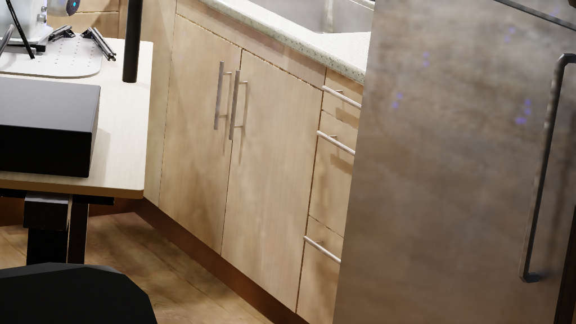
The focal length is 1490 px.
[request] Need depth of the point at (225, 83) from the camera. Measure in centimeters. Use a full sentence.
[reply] The point at (225, 83) is at a depth of 432cm.
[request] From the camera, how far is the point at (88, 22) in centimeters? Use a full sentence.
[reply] Along the camera's viewing axis, the point at (88, 22) is 464cm out.
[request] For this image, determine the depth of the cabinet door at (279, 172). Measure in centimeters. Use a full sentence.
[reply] From where the picture was taken, the cabinet door at (279, 172) is about 411cm away.
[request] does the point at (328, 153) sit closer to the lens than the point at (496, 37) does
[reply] No.
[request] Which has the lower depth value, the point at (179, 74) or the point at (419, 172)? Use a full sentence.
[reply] Of the point at (179, 74) and the point at (419, 172), the shallower in depth is the point at (419, 172).
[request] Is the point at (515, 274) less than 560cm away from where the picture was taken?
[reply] Yes.
